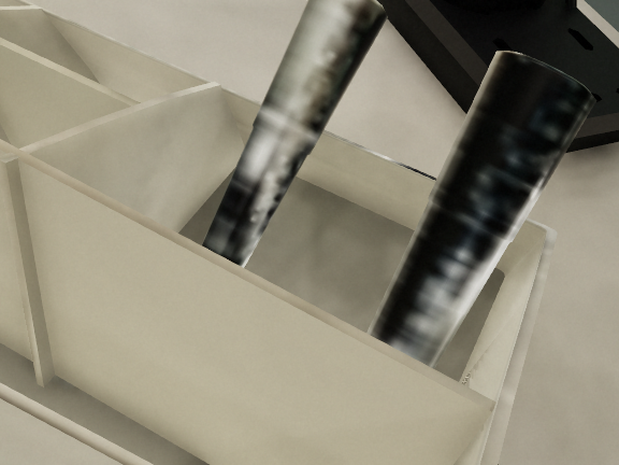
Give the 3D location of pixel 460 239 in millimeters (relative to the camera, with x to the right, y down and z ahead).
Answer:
(38, 2, 231)

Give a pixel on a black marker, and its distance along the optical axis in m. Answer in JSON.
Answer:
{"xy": [503, 156], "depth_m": 0.226}

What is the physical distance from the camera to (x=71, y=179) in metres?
0.178

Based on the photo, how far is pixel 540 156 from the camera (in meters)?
0.227

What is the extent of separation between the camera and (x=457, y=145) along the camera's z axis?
23.6 cm

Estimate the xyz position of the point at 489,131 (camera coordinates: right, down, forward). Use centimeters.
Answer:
(4.4, -2.5, 22.8)

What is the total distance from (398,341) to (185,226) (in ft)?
0.320

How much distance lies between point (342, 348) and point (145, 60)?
0.458ft

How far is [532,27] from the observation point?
1.268 feet

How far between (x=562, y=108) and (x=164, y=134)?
102 millimetres

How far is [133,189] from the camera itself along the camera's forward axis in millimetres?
244

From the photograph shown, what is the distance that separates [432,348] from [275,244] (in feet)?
0.280

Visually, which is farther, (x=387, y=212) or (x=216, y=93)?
(x=387, y=212)

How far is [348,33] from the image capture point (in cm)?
24.1

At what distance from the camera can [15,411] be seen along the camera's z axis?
0.385 ft

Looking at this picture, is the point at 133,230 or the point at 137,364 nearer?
the point at 133,230

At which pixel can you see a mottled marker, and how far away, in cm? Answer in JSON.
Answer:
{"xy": [303, 80], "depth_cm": 24.2}

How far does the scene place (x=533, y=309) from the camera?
0.649ft

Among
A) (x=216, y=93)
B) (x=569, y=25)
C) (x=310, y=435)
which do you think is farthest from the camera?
(x=569, y=25)
